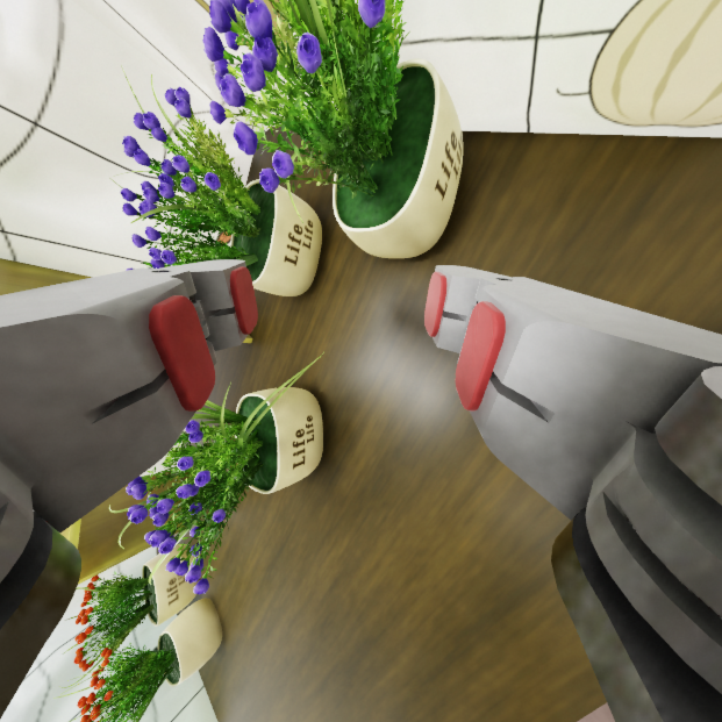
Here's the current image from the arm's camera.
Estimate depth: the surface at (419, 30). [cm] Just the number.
14

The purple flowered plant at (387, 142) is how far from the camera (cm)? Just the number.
15

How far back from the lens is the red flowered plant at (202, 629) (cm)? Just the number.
41

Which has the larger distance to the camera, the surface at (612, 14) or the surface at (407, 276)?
surface at (407, 276)

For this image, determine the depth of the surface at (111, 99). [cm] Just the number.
23

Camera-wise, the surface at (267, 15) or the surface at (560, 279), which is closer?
surface at (267, 15)

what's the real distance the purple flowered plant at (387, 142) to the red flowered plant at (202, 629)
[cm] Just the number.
74

